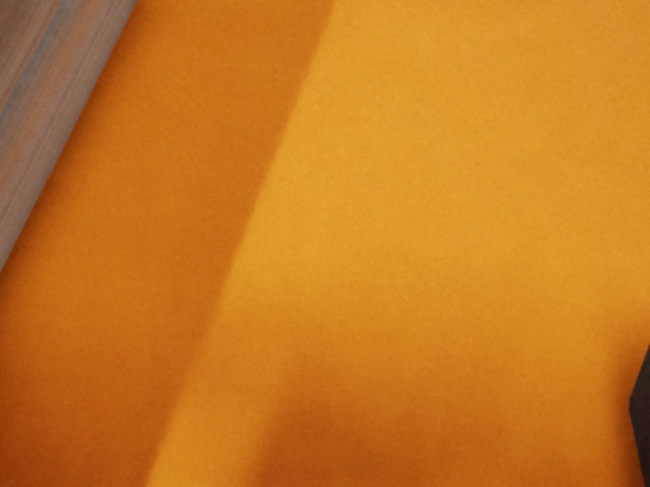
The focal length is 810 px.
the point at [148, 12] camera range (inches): 6.0
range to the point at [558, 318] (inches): 5.2
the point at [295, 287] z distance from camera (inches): 5.2
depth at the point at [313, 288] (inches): 5.2
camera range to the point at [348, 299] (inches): 5.2
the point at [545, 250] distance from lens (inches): 5.4
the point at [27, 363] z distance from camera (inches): 4.9
